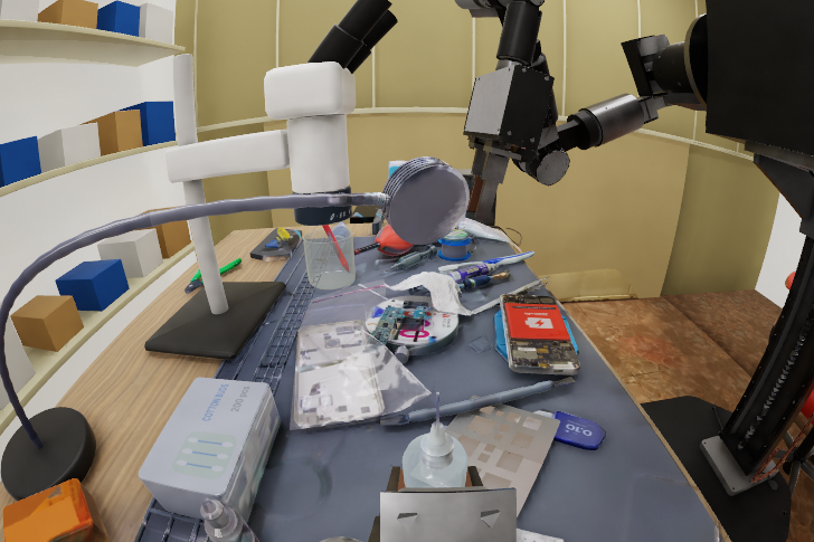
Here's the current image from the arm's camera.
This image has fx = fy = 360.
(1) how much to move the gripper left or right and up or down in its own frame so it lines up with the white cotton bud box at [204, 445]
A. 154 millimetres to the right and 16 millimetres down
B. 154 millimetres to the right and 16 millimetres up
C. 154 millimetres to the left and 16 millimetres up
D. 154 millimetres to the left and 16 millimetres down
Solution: D
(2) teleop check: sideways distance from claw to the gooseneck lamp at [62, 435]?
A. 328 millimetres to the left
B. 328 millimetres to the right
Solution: A
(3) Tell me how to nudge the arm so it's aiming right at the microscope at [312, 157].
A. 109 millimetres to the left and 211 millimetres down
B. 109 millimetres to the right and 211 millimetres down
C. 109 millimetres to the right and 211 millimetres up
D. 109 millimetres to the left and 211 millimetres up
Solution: D
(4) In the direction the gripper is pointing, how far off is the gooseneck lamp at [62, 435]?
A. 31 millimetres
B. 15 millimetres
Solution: A
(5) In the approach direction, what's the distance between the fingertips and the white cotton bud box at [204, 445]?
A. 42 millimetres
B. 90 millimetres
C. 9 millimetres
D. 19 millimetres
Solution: A
